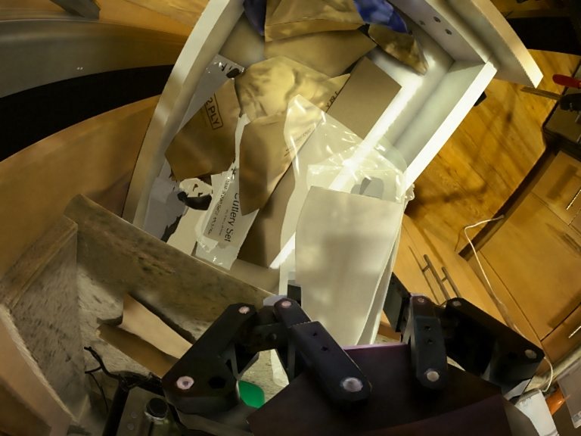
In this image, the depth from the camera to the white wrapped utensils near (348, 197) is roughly 11 centimetres.
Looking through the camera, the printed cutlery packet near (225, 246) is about 32 centimetres away.
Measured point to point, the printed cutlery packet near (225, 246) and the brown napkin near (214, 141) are 13 centimetres apart.
